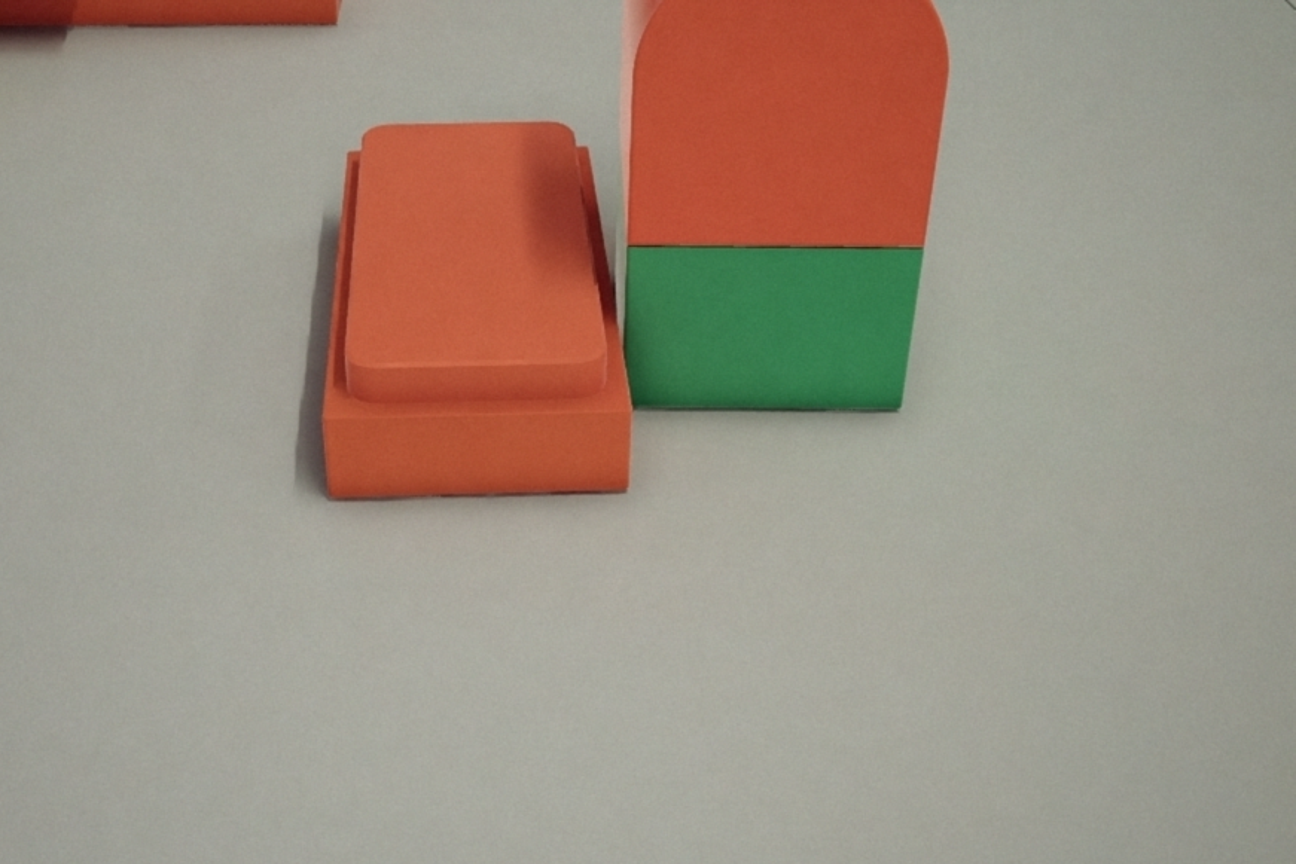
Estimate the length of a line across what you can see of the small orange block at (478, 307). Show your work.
True size ≈ 3.1 cm
Endpoints: (331, 311), (614, 305)
Apparent size = √((614 - 331)² + (311 - 305)²) = 283 px
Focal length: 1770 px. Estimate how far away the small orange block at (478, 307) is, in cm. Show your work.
Distance from the camera = focal length × true size / apparent size = 1770 × 3.1 / 283 = 19.4 cm
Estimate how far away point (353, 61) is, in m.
0.279
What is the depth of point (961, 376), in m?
0.203
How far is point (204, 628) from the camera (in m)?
0.167
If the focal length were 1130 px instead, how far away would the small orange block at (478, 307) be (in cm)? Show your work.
Distance from the camera = focal length × true size / apparent size = 1130 × 3.1 / 283 = 12.4 cm
